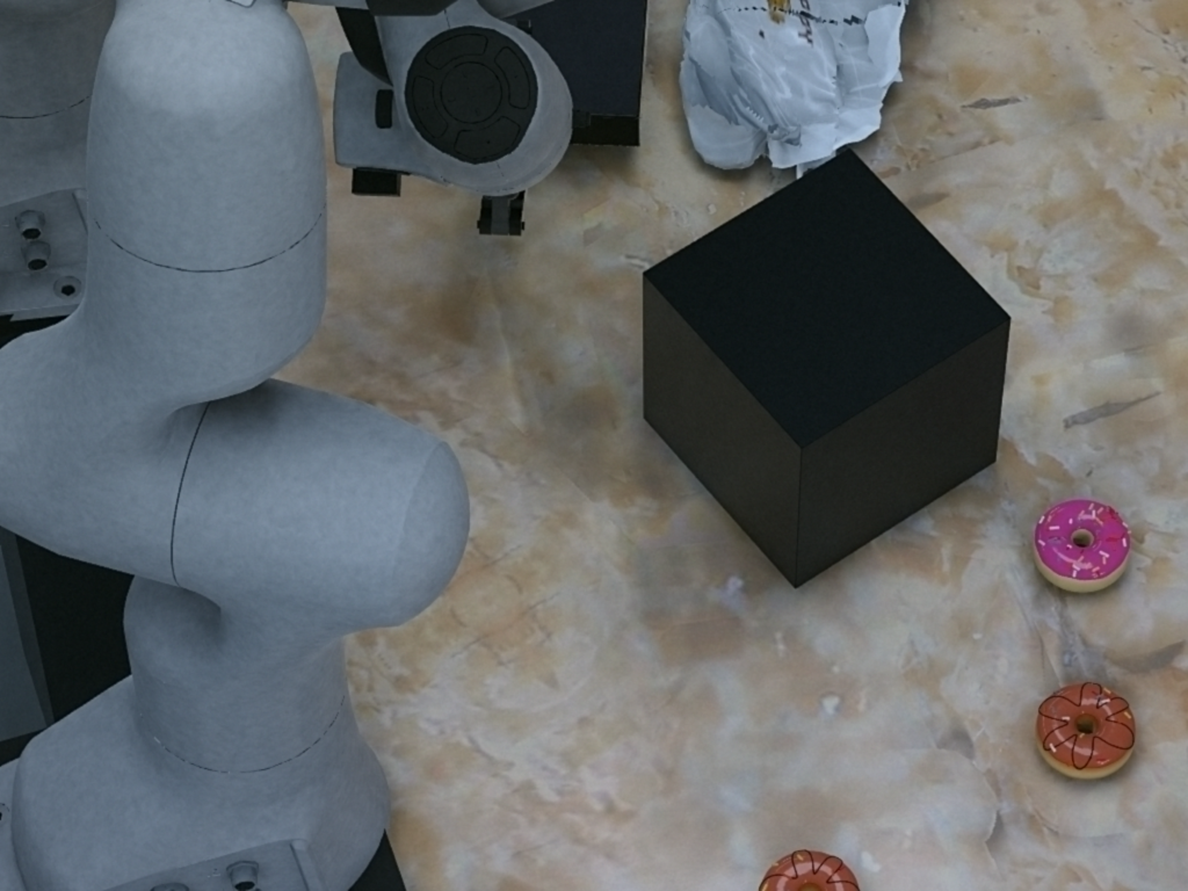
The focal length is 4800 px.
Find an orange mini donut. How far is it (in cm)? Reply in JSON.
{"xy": [1086, 707], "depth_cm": 263.5}
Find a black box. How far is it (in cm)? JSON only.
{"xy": [760, 325], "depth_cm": 262.7}
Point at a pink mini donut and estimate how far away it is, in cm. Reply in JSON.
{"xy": [1099, 569], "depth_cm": 268.5}
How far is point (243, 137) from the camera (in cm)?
211.8
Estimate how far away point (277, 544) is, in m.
2.281
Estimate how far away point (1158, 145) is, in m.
2.874
